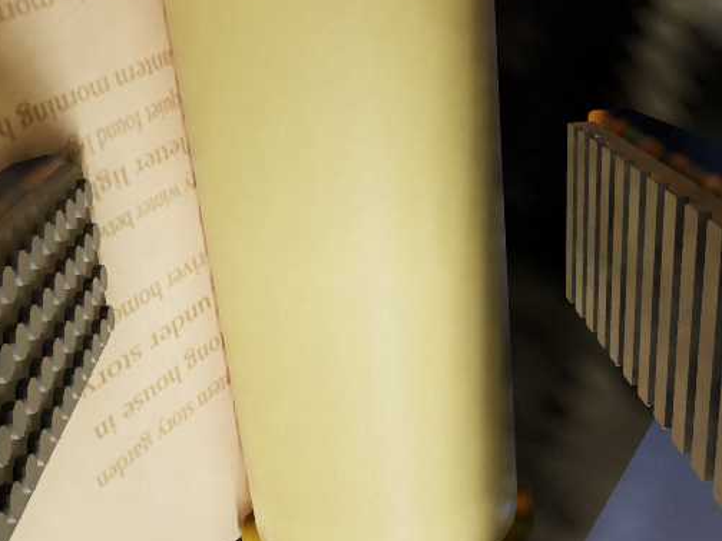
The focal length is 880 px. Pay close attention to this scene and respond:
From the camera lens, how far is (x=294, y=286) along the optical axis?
104 mm

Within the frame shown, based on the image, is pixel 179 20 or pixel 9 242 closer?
pixel 9 242

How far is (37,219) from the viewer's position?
83 millimetres

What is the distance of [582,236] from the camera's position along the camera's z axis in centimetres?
9.9

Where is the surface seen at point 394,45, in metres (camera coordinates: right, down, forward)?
(0.004, -0.024, 0.093)

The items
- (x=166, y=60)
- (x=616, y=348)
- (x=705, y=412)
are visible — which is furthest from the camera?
(x=166, y=60)

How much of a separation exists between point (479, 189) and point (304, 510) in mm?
48

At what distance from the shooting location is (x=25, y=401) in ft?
0.243

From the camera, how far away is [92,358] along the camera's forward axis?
9.5 centimetres

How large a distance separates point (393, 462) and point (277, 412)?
0.053ft

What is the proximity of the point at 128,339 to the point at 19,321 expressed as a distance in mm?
38

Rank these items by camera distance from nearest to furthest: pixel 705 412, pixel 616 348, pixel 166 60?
pixel 705 412 → pixel 616 348 → pixel 166 60

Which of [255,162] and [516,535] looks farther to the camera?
[516,535]

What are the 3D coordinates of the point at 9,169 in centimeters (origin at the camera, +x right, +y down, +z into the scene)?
(-3.8, -1.1, 9.4)

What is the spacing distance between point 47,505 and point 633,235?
0.076 meters

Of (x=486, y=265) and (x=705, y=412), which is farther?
(x=486, y=265)

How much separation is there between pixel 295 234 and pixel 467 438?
0.120ft

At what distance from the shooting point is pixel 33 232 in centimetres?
8.2

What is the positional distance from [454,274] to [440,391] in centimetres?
1.5

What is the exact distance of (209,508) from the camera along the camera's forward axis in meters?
0.130

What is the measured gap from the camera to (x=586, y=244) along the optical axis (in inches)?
3.89

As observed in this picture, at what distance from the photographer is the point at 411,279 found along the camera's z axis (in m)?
0.103

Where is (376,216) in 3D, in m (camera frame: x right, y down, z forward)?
(0.002, -0.006, 0.099)
